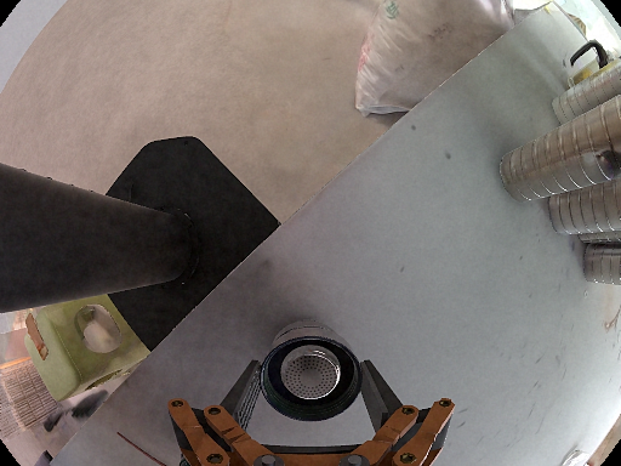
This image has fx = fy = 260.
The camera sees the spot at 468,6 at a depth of 0.347 m.
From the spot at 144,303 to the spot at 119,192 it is 0.294 m.
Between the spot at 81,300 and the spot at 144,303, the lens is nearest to the spot at 144,303.
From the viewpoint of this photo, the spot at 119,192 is 0.533 m away.
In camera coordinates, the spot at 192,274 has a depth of 0.523 m.
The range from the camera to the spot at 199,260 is 0.526 m.
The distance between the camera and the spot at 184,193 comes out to 0.535 m.
